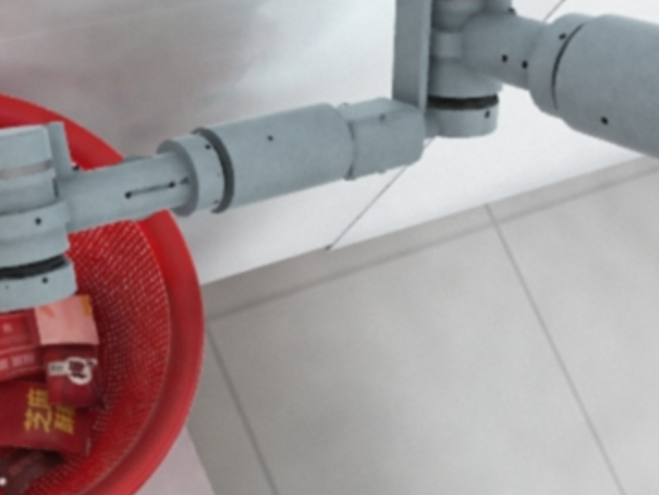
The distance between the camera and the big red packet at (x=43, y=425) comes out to 2.8 feet.
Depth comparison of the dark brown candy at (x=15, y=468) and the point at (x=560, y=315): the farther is the point at (x=560, y=315).
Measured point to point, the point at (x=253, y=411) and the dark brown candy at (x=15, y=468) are 3.0 feet apart.
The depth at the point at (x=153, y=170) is 2.1 feet.
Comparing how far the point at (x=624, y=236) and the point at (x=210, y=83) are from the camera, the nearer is the point at (x=210, y=83).
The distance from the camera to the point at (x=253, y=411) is 5.7 feet.
